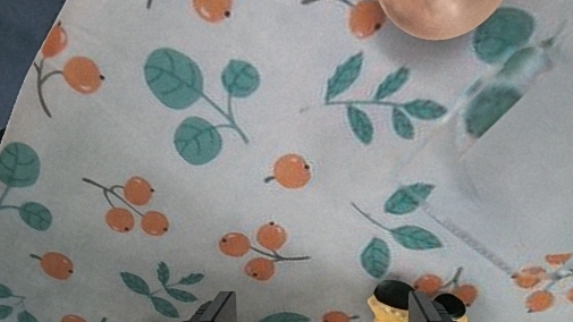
Find: distance between gripper tips and the spot at 396,44. Report lengths in cm. A rough figure will do. Format: JSON
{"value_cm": 15}

In the approach direction, what's the distance between the fingertips and the spot at 256,208, in cm? A rough figure will do. Format: JSON
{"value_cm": 8}

What vertical jog, in the gripper's own frame, puts the fingertips in line with the spot at 62,66, in cm? A rough figure will do. Format: JSON Count up as positive.
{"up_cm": 13}

For alignment with the spot at 256,208, is a left correction of the hand required? Format: JSON
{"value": true}

The spot at 62,66, relative to the gripper: left side or right side? Format: JSON
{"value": "left"}

Tell me the distance from the camera to the spot at 62,66. Report lengths in cm. A rough figure will do. Format: JSON
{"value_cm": 24}

